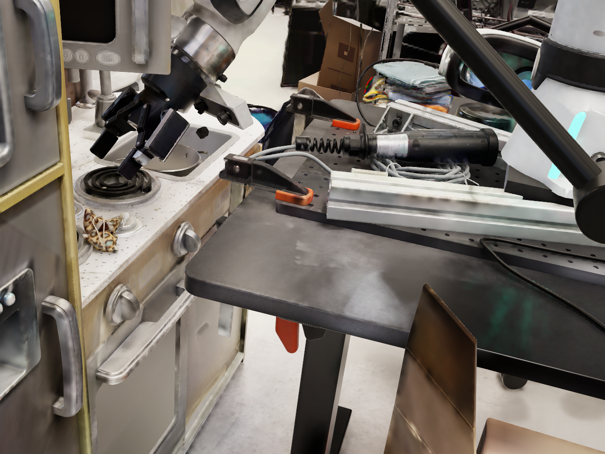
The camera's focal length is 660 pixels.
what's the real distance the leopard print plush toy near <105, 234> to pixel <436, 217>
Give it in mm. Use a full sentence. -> Measured point to point, the leopard print plush toy near <105, 234> and pixel <436, 217> are 435 mm apart.
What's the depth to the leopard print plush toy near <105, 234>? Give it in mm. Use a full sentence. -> From the viewpoint of this photo, the leopard print plush toy near <105, 234> is 862 mm away.
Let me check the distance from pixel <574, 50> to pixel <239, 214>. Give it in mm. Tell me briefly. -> The distance from pixel <574, 50> to pixel <239, 214> is 382 mm.
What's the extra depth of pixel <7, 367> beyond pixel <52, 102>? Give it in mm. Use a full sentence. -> From the viewpoint, pixel <7, 367> is farther than pixel <52, 102> by approximately 108 mm.
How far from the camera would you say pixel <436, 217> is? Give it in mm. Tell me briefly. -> In camera coordinates, pixel <436, 217> has a depth of 693 mm.
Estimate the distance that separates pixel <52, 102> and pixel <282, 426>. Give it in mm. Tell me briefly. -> The distance from pixel <52, 102> to pixel <282, 426> is 984 mm.
